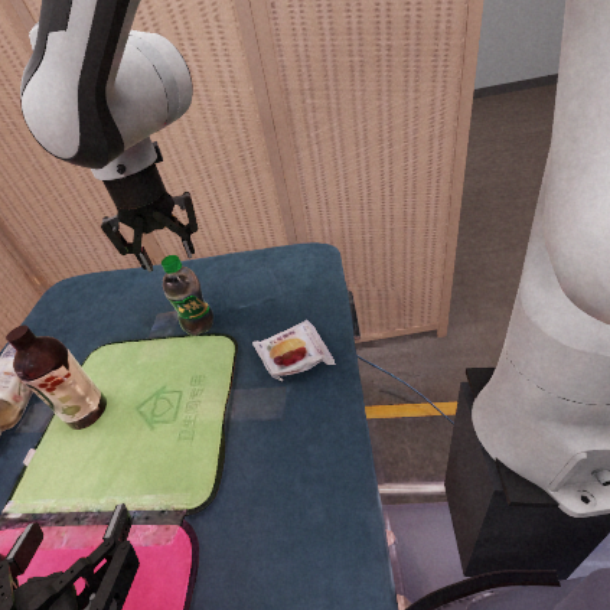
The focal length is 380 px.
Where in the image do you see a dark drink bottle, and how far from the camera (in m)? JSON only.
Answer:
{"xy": [185, 302], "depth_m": 0.631}

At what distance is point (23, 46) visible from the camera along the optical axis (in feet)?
2.683

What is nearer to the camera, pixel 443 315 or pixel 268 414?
pixel 268 414

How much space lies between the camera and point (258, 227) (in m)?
1.146

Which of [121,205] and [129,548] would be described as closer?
[129,548]

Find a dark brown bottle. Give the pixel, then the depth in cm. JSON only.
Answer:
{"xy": [56, 385], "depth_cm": 51.1}

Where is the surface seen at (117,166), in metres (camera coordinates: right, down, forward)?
(-0.239, -0.177, 0.441)

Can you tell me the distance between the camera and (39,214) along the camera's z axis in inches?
46.11

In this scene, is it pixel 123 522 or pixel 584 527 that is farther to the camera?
pixel 584 527

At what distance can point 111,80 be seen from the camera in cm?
28.2

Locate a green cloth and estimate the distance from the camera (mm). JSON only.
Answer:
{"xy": [155, 452], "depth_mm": 541}

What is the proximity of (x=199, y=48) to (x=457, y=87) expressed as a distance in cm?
62.8

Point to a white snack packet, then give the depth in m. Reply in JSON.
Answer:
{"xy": [293, 349], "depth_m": 0.607}

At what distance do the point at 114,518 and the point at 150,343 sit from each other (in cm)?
36.4

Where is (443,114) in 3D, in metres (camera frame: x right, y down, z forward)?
(0.344, -0.494, 0.954)

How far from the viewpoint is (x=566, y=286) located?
0.233 m

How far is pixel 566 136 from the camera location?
22.5 centimetres

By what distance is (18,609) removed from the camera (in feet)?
1.012

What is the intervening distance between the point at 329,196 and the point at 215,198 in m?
0.339

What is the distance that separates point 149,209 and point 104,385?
0.320 meters

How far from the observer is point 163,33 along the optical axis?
783 mm
